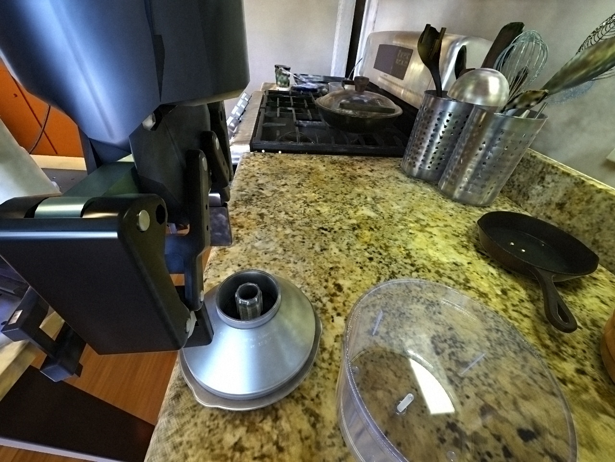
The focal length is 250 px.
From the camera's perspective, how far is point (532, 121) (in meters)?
0.420

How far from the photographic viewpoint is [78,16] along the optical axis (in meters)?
0.055

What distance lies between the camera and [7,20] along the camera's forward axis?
5.7cm

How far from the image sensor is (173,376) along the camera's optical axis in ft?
0.782

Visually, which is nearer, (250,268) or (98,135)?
(98,135)

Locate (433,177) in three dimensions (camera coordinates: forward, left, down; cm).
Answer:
(60.0, -30.6, -12.9)

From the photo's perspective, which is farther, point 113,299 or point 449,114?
point 449,114

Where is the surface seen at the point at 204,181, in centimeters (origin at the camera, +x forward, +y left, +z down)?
(10.4, 4.3, -2.1)

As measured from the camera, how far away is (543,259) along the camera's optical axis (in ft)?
1.329

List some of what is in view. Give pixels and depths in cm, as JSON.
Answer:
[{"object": "silver conical appliance component", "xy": [253, 322], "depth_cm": 19.6}, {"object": "stove grate", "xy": [354, 148], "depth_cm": 70.4}, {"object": "large pan", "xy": [357, 122], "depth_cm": 69.9}, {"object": "dark utensil", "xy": [432, 41], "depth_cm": 55.3}, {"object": "silver utensil holder", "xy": [520, 126], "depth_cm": 42.6}, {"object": "small black frying pan", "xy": [532, 235], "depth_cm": 45.2}]

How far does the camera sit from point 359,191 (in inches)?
21.60

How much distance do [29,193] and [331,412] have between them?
50.6 cm

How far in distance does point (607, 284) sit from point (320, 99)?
761mm

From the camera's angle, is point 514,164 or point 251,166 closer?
point 514,164

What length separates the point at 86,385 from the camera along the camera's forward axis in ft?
3.273

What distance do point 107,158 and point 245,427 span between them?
0.765 feet

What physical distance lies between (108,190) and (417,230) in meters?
0.460

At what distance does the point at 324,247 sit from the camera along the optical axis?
15.59 inches
